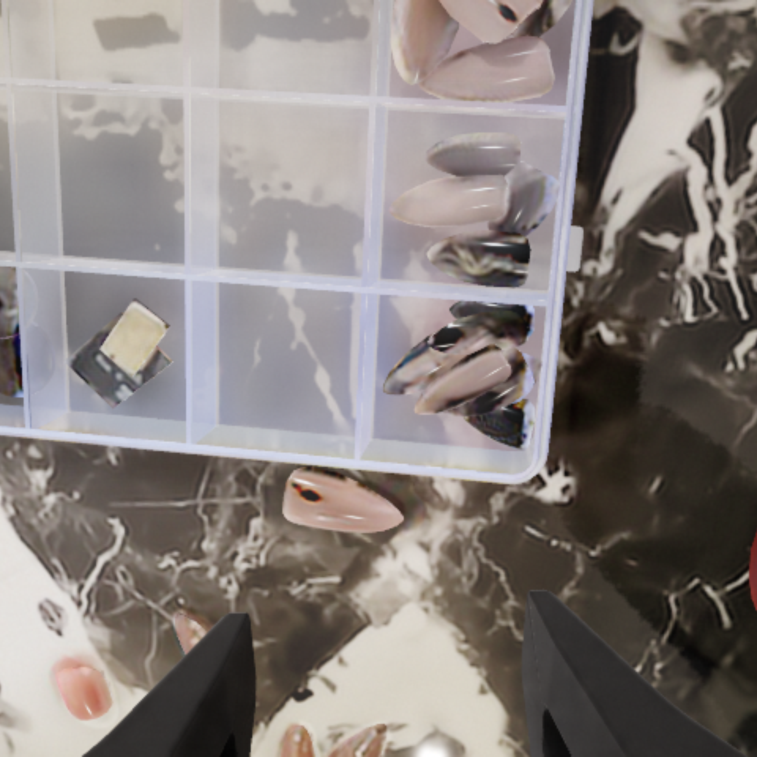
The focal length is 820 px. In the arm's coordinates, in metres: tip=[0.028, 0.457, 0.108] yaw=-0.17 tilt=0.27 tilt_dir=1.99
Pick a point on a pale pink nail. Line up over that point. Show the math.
Pale pink nail: at (360, 513)
Spot straight below the gripper: (434, 475)
Gap right in the picture: about -0.015 m
Gap up in the picture: about -0.008 m
Picture right, in the arm's axes = (cos(yaw), sin(yaw)) = (cos(-0.17), sin(-0.17)) = (0.986, -0.169)
Picture up, in the arm's axes = (-sin(yaw), cos(yaw)) = (0.169, 0.986)
Move = gap right * picture right + gap up * picture up = -0.015 * (0.986, -0.169) + (-0.008) * (0.169, 0.986) = (-0.016, -0.005) m
Goal = tip + move = (0.028, 0.457) + (-0.016, -0.005) = (0.012, 0.452) m
Length of the move = sqrt((-0.016)^2 + (-0.005)^2) = 0.017 m
Already lined up (within 0.02 m)? 0.017 < 0.02, so yes
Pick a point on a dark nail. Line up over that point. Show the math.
Dark nail: at (494, 423)
Spot straight below the gripper: (434, 475)
Gap right in the picture: about 0.012 m
Gap up in the picture: about 0.013 m
Picture right, in the arm's axes = (cos(yaw), sin(yaw)) = (cos(-0.17), sin(-0.17)) = (0.986, -0.169)
Picture up, in the arm's axes = (-sin(yaw), cos(yaw)) = (0.169, 0.986)
Move = gap right * picture right + gap up * picture up = 0.012 * (0.986, -0.169) + 0.013 * (0.169, 0.986) = (0.014, 0.011) m
Goal = tip + move = (0.028, 0.457) + (0.014, 0.011) = (0.042, 0.468) m
Length of the move = sqrt(0.014^2 + 0.011^2) = 0.018 m
Already lined up (within 0.02 m)? 0.018 < 0.02, so yes
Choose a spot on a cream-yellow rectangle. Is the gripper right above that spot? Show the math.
Cream-yellow rectangle: at (134, 339)
Spot straight below the gripper: (434, 475)
Gap right in the picture: about -0.060 m
Gap up in the picture: about 0.028 m
Picture right, in the arm's axes = (cos(yaw), sin(yaw)) = (cos(-0.17), sin(-0.17)) = (0.986, -0.169)
Picture up, in the arm's axes = (-sin(yaw), cos(yaw)) = (0.169, 0.986)
Move = gap right * picture right + gap up * picture up = -0.060 * (0.986, -0.169) + 0.028 * (0.169, 0.986) = (-0.054, 0.038) m
Goal = tip + move = (0.028, 0.457) + (-0.054, 0.038) = (-0.026, 0.495) m
Length of the move = sqrt((-0.054)^2 + 0.038^2) = 0.066 m
Lined up (within 0.02 m)? 0.066 >= 0.02, so no
